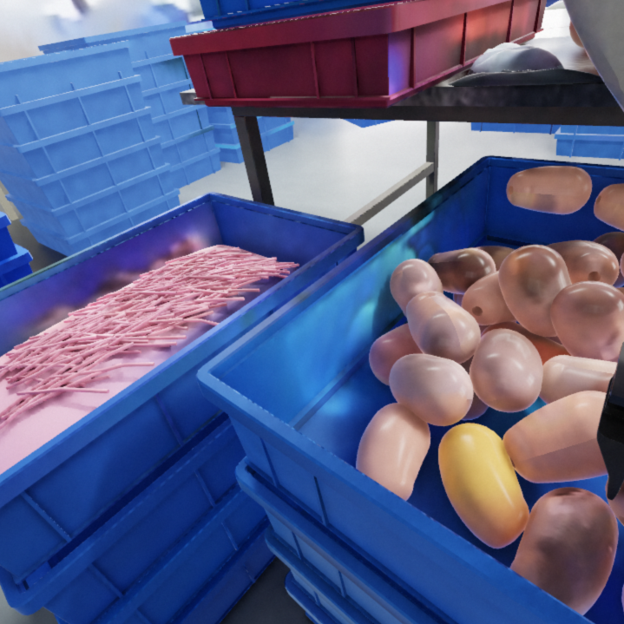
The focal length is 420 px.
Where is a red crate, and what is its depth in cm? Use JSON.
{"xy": [397, 42], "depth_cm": 45.9}
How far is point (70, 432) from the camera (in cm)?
42.6
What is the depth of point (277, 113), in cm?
89.1
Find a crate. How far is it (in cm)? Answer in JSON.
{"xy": [314, 585], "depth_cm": 51.5}
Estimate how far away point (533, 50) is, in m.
0.55
